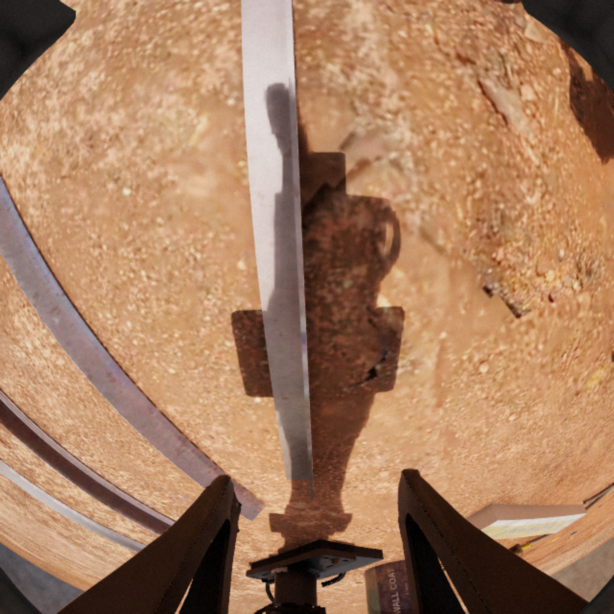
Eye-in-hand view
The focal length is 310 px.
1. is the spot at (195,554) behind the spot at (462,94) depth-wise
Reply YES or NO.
NO
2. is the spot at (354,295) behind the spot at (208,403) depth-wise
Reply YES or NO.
NO
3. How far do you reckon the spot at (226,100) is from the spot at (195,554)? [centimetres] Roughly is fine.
17
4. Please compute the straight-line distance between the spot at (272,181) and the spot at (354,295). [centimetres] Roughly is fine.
7
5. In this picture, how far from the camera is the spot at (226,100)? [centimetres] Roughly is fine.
12
